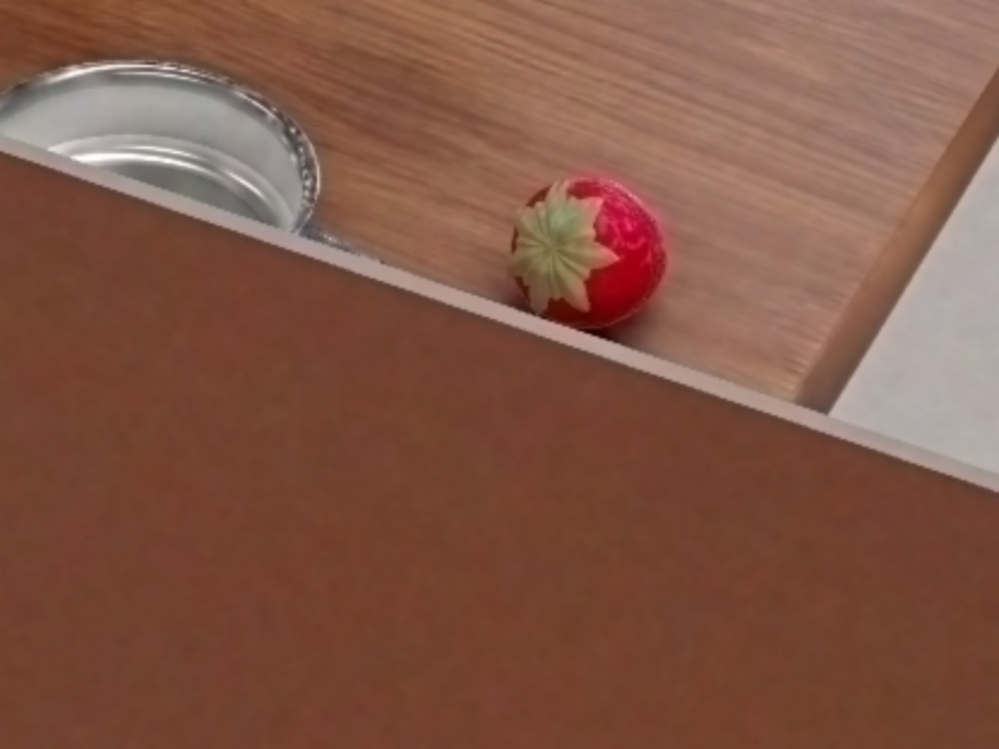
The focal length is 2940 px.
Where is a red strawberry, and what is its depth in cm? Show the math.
Position in the image: (596, 274)
Endpoints: (543, 188), (628, 316)
Apparent size = sqrt((628 - 543)^2 + (316 - 188)^2) = 154 px
True size: about 4.1 cm
Depth = focal length * true size / apparent size = 2940 * 4.1 / 154 = 78.3 cm
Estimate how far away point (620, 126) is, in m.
0.860
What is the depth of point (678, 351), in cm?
78.8
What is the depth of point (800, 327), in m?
0.802
